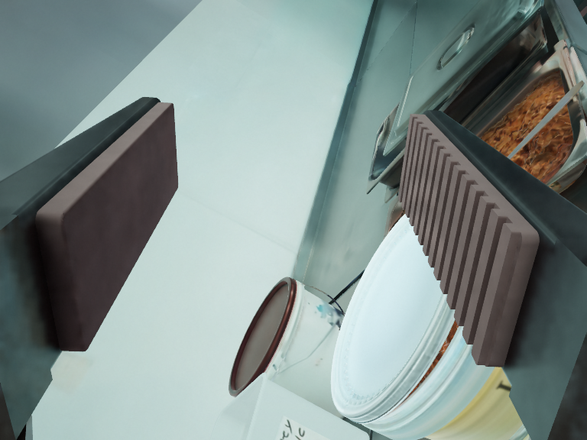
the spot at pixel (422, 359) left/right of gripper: right
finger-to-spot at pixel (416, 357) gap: 392 millimetres
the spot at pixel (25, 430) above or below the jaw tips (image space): below
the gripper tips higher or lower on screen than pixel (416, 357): higher
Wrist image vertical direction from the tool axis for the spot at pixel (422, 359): down
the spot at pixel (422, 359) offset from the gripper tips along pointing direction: 252 millimetres
